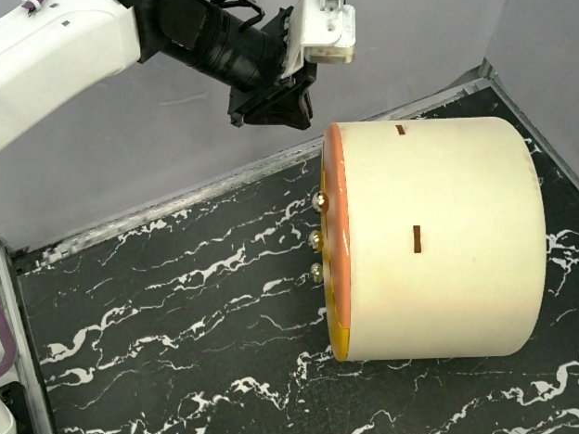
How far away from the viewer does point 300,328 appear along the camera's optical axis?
72.3 centimetres

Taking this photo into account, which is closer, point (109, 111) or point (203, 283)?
point (109, 111)

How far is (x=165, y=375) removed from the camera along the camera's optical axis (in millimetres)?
700

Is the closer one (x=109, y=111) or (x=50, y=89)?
(x=50, y=89)

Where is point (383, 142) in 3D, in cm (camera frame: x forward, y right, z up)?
(55.1, 8.4, 6.6)

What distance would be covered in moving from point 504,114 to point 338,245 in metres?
0.470

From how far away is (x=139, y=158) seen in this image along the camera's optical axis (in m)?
0.788

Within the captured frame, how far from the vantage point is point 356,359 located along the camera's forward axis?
0.587m

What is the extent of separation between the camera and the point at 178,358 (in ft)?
2.326

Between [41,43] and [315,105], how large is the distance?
52.6 centimetres

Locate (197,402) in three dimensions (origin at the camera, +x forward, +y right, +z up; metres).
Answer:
(0.684, -0.102, -0.205)

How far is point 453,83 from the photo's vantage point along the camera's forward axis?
0.999m

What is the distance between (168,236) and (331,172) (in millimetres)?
315

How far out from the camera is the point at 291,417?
67.4cm

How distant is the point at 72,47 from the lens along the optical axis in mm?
392

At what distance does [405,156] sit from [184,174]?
1.321ft

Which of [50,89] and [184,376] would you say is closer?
[50,89]
